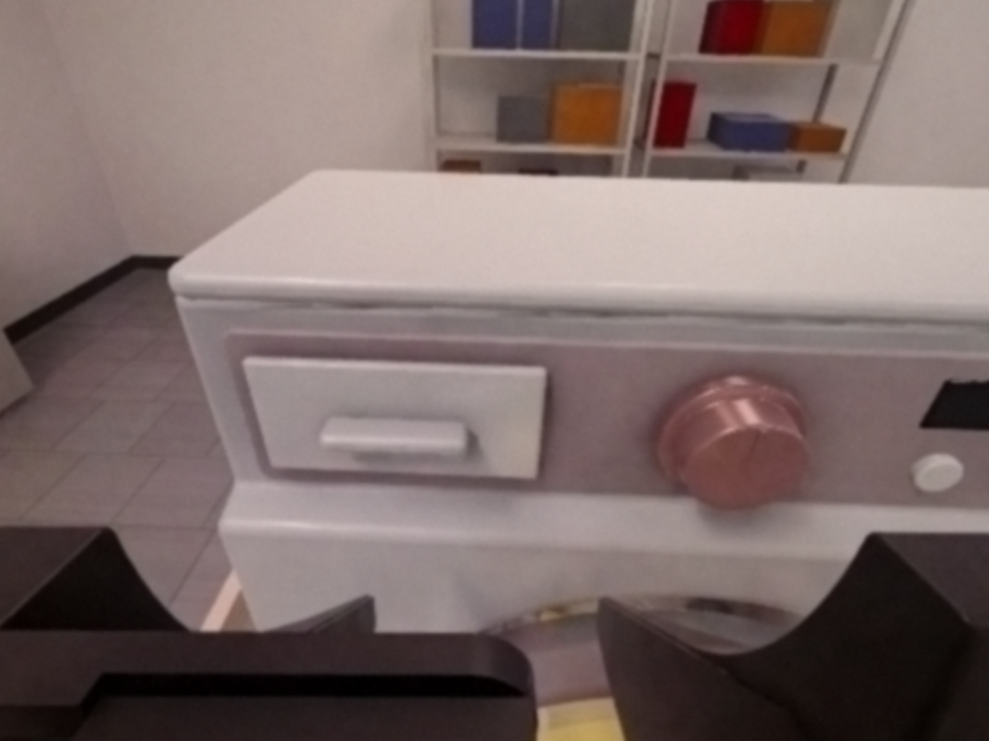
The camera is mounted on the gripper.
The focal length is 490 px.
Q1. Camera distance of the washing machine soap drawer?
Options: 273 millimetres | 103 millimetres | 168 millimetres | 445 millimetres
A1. 168 millimetres

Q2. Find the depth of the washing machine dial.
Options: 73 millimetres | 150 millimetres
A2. 150 millimetres

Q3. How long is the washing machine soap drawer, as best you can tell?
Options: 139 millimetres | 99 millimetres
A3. 99 millimetres

